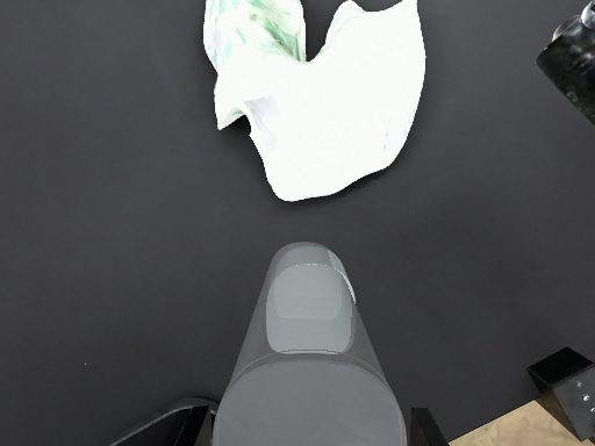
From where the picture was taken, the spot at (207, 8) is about 294 millimetres away.
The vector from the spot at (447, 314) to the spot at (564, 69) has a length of 260 millimetres.
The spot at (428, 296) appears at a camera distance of 341 millimetres.
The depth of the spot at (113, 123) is 327 millimetres.
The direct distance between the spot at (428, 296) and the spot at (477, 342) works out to 70 millimetres.
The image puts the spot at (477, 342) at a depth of 345 millimetres.
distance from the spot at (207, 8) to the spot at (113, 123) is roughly 138 millimetres
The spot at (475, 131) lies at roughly 324 millimetres from the camera.
